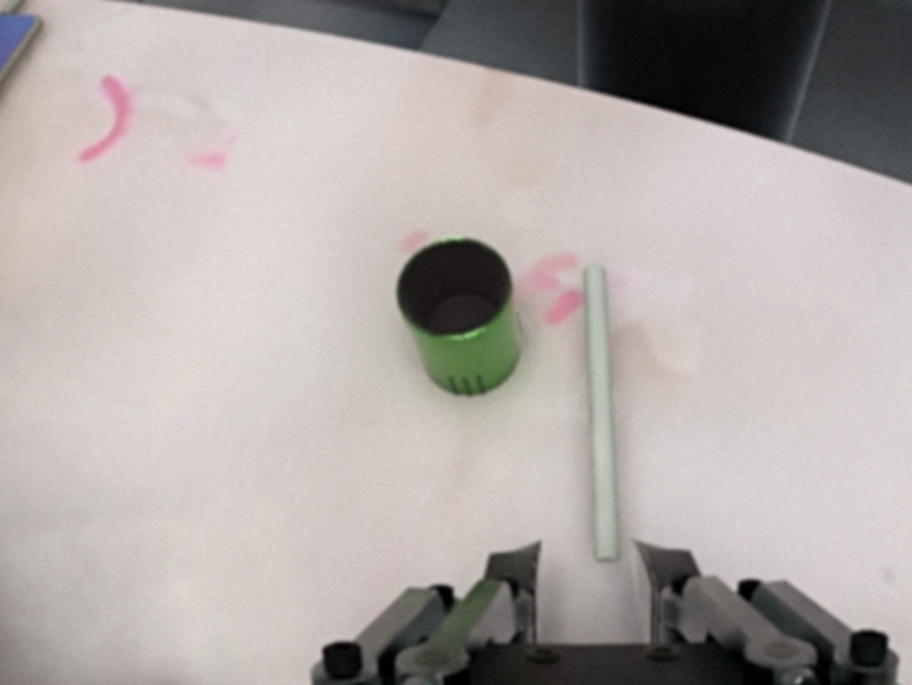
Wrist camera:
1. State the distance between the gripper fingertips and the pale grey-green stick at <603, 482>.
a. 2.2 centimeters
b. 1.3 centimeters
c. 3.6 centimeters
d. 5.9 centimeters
c. 3.6 centimeters
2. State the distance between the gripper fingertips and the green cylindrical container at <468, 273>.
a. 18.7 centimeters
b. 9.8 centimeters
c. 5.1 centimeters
b. 9.8 centimeters
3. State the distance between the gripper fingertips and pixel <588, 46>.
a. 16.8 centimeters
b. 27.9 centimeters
b. 27.9 centimeters
